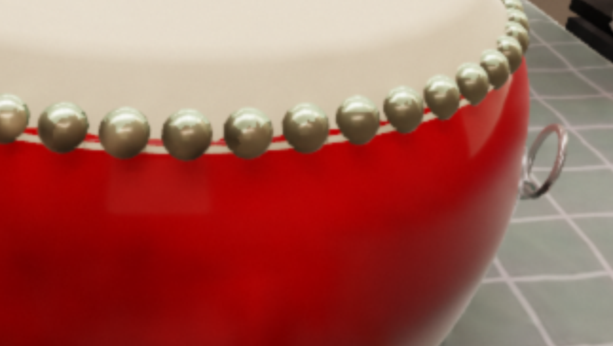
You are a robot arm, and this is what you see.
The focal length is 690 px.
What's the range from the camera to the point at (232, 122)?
About 13.8 cm
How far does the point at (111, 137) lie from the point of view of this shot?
About 13.2 cm
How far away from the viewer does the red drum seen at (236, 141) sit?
About 13.8 cm
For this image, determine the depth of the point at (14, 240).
About 13.9 cm
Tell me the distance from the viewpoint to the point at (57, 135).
About 13.1 cm
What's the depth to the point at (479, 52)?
About 18.2 cm
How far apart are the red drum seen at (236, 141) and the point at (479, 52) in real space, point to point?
About 7.7 cm
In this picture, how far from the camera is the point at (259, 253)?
About 14.6 cm
